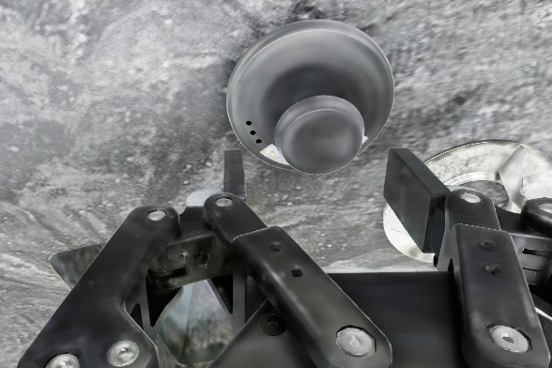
[request] How far to go forward till I'm level with the black kettle lid at x=300, y=84? Write numbers in words.
[reply] Thirty-six millimetres
[request] gripper to pixel x=93, y=102: go left or go right?
[reply] Left
[request] Along the approach axis only, how far from the fingertips to pixel x=93, y=102? Write numbers in words.
[reply] Sixty-one millimetres
[request] What's the approach distance from the fingertips to pixel x=98, y=154? Write numbers in words.
[reply] Sixty-eight millimetres
[request] On which side, left or right, of the fingers is pixel x=98, y=154?
[reply] Left
